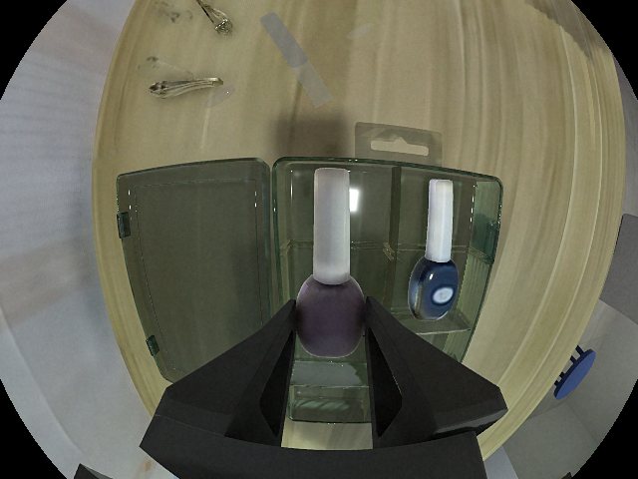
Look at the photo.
> From this vantage point, how far off is the translucent nail file at pixel (298, 65)?
Options: 31 mm | 238 mm | 121 mm | 61 mm
121 mm
> Estimate how far from the lens the navy nail polish bottle at pixel (433, 284) is.
Options: 130 mm | 72 mm
130 mm
> What is the distance between the camera and the purple nail polish bottle at pixel (323, 309)?
Options: 100 mm | 58 mm
100 mm
> is the camera less than 40 mm away from the surface at (353, 320)
Options: Yes | No
No
> How much distance lies between the surface at (335, 347) and the translucent nail file at pixel (298, 65), point to point?
Options: 160 mm | 106 mm | 242 mm
160 mm
> What's the distance from my viewpoint to the surface at (345, 272)?
Options: 141 mm | 100 mm | 199 mm
100 mm
> Order the surface at (201, 417) and the surface at (276, 340) by distance to the camera: which is closest?
Options: the surface at (276, 340) | the surface at (201, 417)
the surface at (201, 417)
> Which sits in front relative to the camera, the surface at (335, 347) or the surface at (374, 415)?
Options: the surface at (374, 415) | the surface at (335, 347)
the surface at (374, 415)
